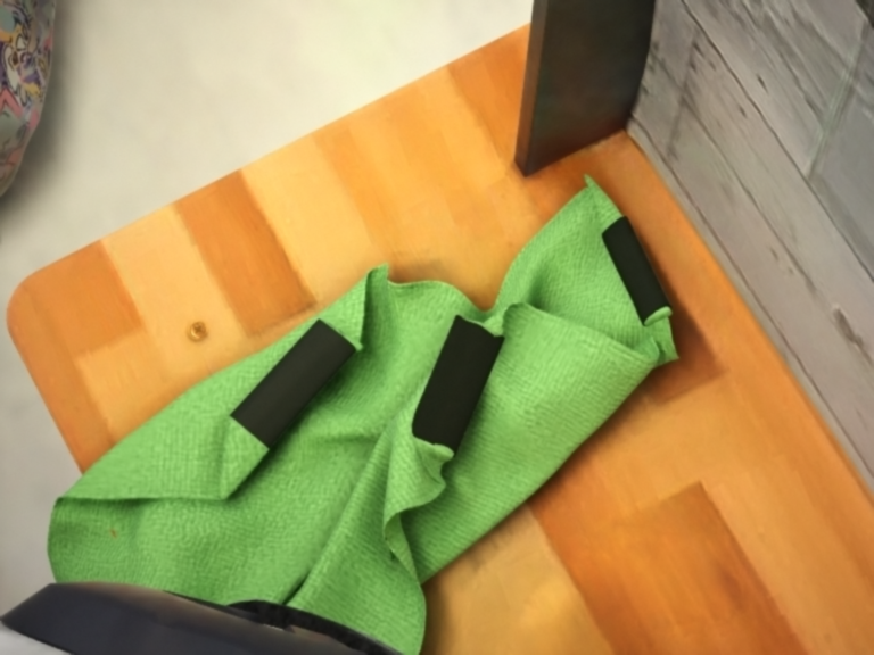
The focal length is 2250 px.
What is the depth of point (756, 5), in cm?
70.0
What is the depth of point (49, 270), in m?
0.86
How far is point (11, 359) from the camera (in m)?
1.46
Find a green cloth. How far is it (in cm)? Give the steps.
Pixel: (347, 458)
Opposite edges: (295, 328), (449, 563)
Size in the image = sqrt((449 - 295)^2 + (563 - 328)^2) = 281 px
Real size: about 10.3 cm
Distance = focal length * real size / size in the image = 2250 * 10.3 / 281 = 82.5 cm
